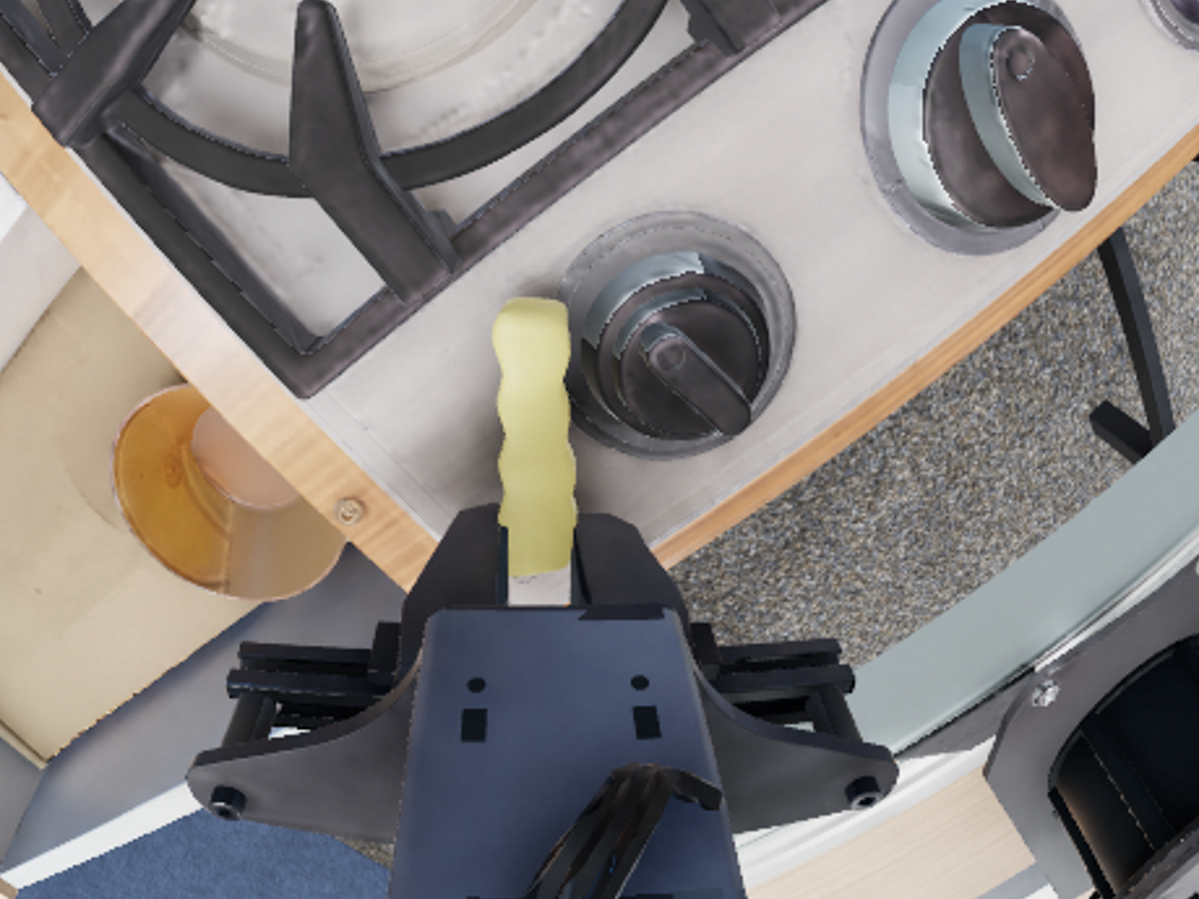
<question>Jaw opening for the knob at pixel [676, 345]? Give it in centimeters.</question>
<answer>3.4</answer>
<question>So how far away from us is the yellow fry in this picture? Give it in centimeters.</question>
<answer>13.5</answer>
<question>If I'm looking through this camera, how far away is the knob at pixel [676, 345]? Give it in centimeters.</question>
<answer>11.9</answer>
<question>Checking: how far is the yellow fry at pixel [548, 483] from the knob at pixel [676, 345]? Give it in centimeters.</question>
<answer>3.4</answer>
